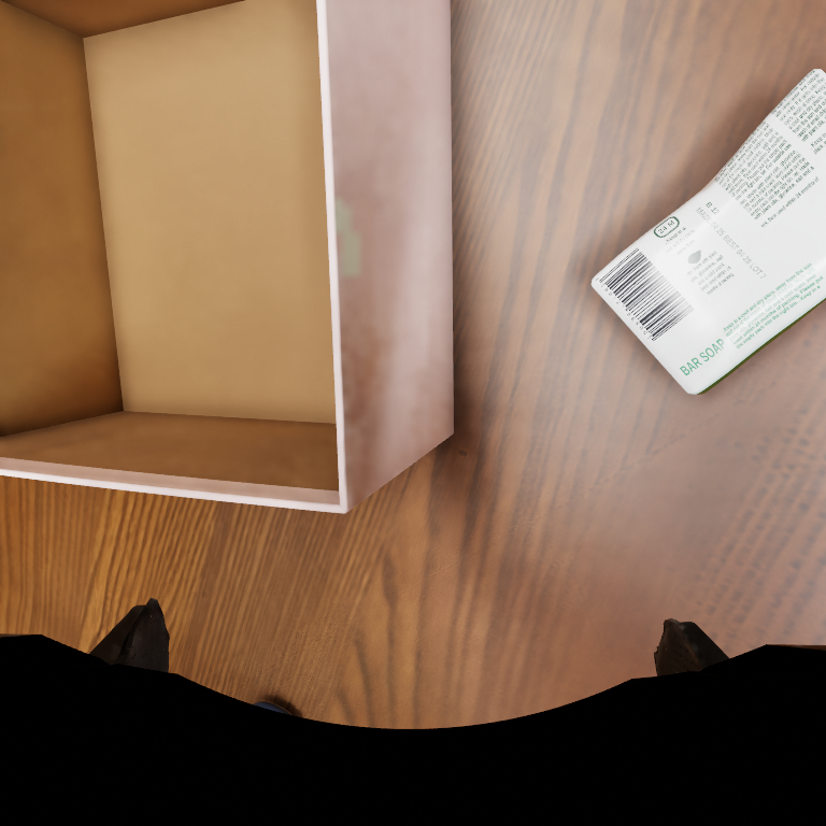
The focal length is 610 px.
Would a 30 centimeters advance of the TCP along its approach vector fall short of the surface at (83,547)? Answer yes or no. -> No.
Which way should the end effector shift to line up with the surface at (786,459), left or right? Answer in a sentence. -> To center on the surface at (786,459), the arm must translate right.
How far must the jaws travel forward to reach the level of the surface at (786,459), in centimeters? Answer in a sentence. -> The forward offset of the surface at (786,459) from the gripper's fingertips along the gripper's axis is 9.5 centimeters.
